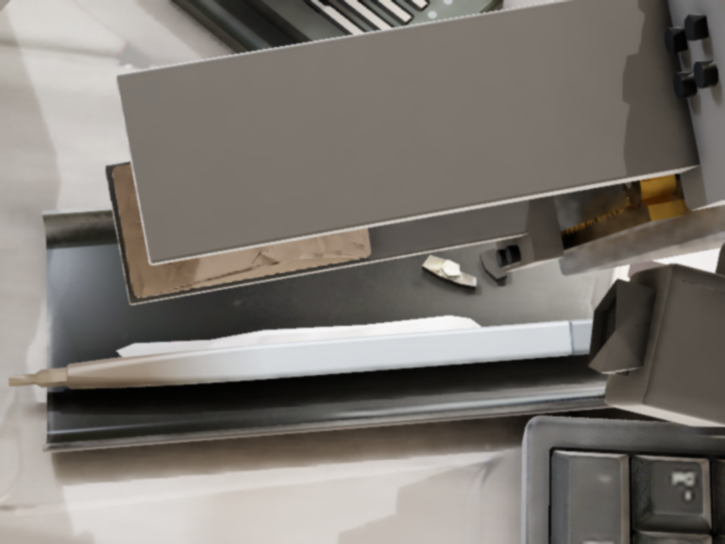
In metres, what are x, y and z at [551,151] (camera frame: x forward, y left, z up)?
(0.240, -0.026, 0.017)

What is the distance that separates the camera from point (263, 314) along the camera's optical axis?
441 millimetres

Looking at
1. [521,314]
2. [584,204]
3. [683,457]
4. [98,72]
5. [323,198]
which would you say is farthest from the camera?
[98,72]

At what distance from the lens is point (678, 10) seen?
0.240 m

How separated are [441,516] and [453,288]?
2.39 inches

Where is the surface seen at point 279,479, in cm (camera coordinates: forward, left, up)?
(42.4, 2.0, -5.1)

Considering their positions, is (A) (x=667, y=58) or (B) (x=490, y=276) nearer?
(A) (x=667, y=58)

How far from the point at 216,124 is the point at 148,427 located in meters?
0.203

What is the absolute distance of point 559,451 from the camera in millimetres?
404

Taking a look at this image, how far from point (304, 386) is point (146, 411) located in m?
0.039

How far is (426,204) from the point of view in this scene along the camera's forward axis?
0.238 metres

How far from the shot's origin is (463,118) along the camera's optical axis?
239 millimetres

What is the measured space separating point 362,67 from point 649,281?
0.078 m

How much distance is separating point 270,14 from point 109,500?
5.60 inches

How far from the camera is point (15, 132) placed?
46.9cm

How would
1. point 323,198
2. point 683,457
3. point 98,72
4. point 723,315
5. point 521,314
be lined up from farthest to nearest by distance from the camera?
point 98,72, point 521,314, point 683,457, point 723,315, point 323,198

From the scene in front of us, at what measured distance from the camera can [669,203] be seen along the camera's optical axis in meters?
0.289

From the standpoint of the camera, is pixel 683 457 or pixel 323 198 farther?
pixel 683 457

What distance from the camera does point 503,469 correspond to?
0.425m

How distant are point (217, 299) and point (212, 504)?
0.054 metres

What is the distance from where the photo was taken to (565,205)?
1.163 ft

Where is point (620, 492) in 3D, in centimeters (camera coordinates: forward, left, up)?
(39.5, -5.9, -5.0)

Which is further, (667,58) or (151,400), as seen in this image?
(151,400)
